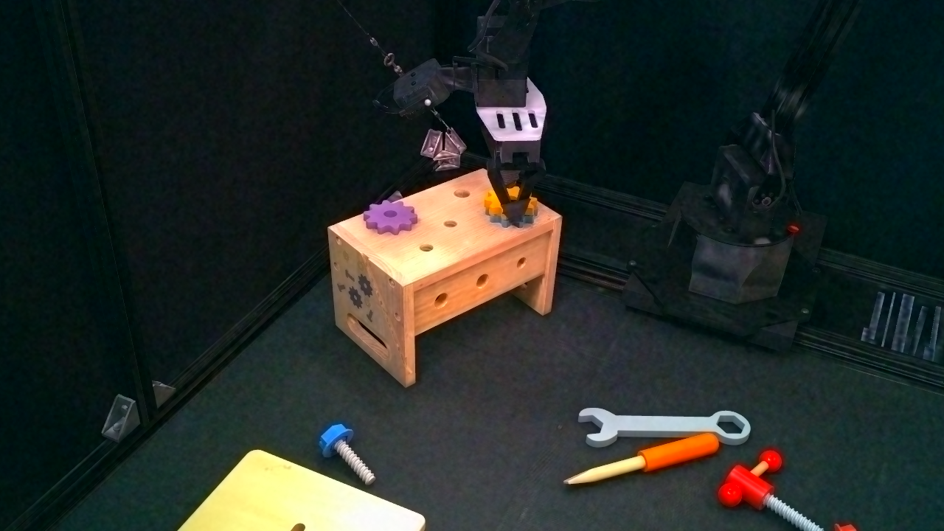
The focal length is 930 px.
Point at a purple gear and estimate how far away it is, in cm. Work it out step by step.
Position in the image: (391, 214)
Opposite edges: (363, 216), (417, 218)
Apparent span = √((417 - 363)² + (218 - 216)²) = 54 px
Actual span ≈ 5.4 cm
Distance = focal length × actual span / apparent span = 930 × 5.4 / 54 = 93.0 cm
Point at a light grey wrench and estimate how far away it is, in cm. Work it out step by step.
Position in the image: (630, 426)
Opposite edges: (600, 427), (750, 427)
Apparent span = 750 - 600 = 150 px
Actual span ≈ 14.4 cm
Distance = focal length × actual span / apparent span = 930 × 14.4 / 150 = 89.3 cm
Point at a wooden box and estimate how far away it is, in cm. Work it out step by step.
Position in the image: (464, 240)
Opposite edges: (335, 319), (560, 233)
Apparent span = √((560 - 335)² + (319 - 233)²) = 241 px
Actual span ≈ 25.3 cm
Distance = focal length × actual span / apparent span = 930 × 25.3 / 241 = 97.6 cm
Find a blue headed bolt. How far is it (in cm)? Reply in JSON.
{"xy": [338, 441], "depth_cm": 83.7}
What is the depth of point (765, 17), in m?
1.104
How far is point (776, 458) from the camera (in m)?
0.847
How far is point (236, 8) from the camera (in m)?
0.837
